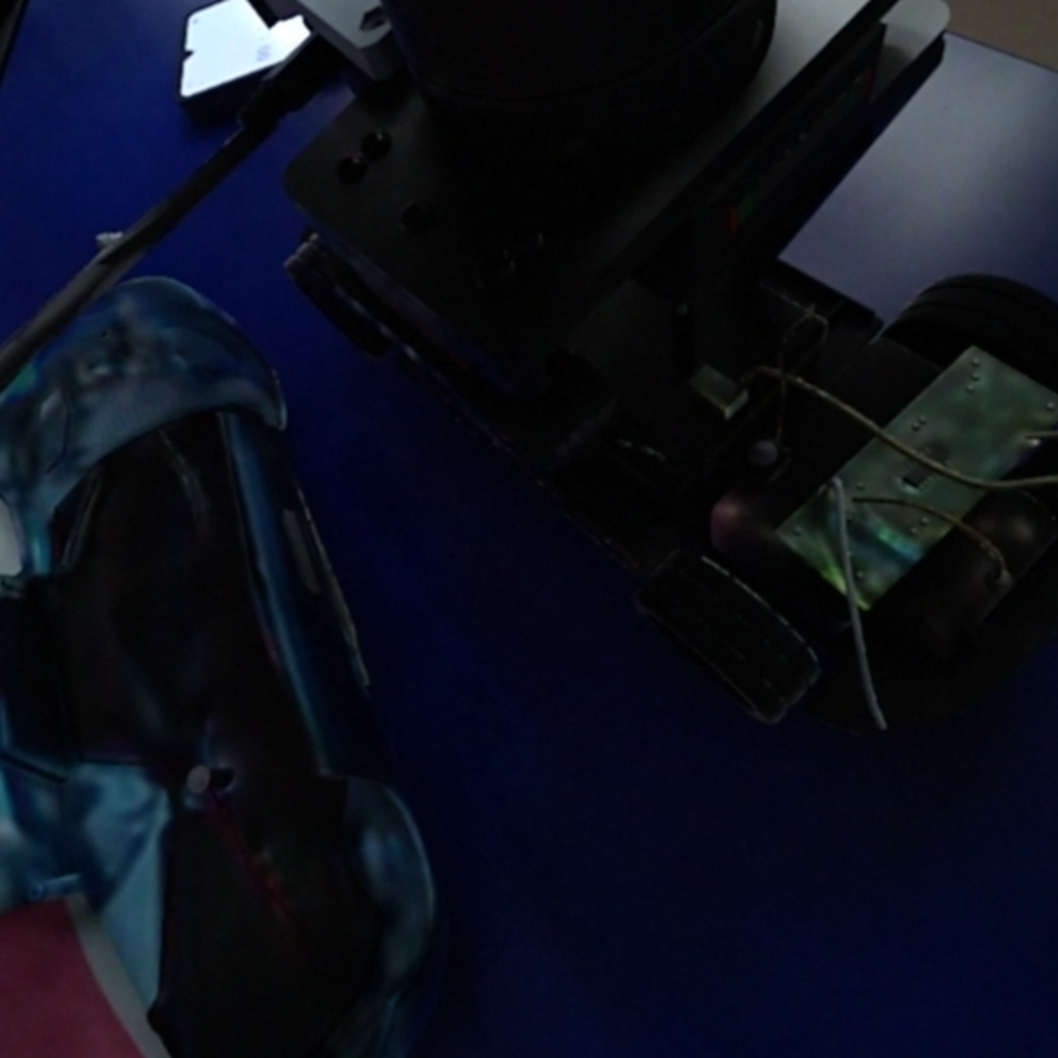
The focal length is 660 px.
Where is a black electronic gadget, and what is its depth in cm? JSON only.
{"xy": [889, 438], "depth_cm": 12.3}
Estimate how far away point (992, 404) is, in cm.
13.6
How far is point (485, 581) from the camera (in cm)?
23.6
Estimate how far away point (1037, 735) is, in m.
0.179
